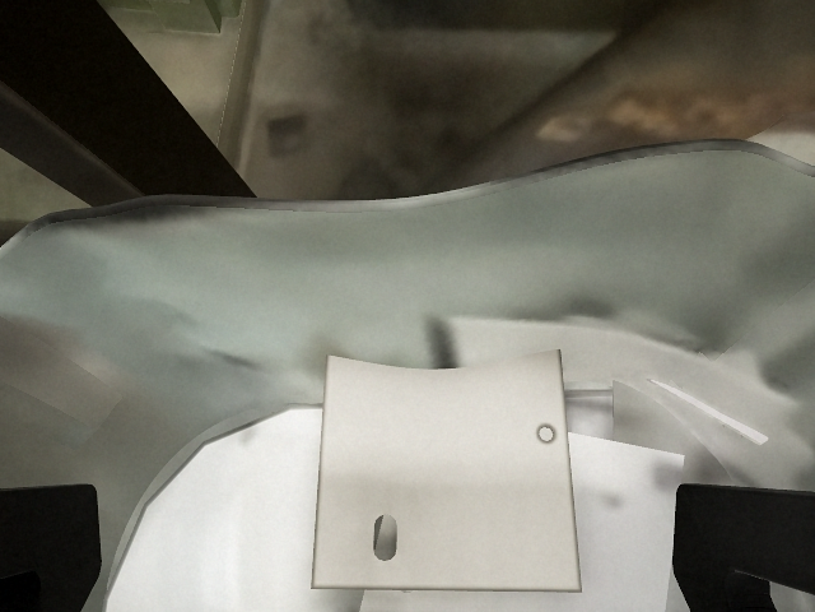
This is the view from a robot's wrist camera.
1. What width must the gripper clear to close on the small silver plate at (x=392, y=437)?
7.2 centimetres
